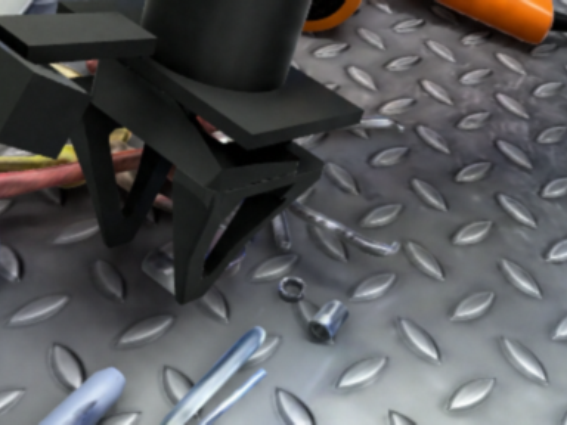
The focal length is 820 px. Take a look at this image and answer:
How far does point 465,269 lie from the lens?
0.388 meters

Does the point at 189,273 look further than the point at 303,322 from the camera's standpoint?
No

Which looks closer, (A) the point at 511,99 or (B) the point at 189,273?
(B) the point at 189,273

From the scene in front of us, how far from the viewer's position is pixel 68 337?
1.124ft

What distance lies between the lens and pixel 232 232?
33.9cm

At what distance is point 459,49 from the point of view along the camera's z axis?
535 mm

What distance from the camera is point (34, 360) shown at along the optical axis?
33.3 centimetres

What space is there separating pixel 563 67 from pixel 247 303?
11.56 inches

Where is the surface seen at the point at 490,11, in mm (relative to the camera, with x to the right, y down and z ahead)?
(135, -132, 532)

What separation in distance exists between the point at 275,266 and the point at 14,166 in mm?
129

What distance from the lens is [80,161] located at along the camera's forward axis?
0.333 metres

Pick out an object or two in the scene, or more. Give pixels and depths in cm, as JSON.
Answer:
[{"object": "red handled pliers", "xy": [62, 173], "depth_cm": 37.6}, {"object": "small steel spacer", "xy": [332, 310], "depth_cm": 34.9}]

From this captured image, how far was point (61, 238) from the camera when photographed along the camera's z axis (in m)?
0.380

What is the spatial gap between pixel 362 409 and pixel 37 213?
0.587 feet

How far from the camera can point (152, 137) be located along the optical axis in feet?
0.963

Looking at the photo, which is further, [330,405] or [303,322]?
[303,322]

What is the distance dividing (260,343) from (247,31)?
0.132 meters

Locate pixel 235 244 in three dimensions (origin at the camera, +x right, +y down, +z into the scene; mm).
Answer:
(-20, 13, 338)
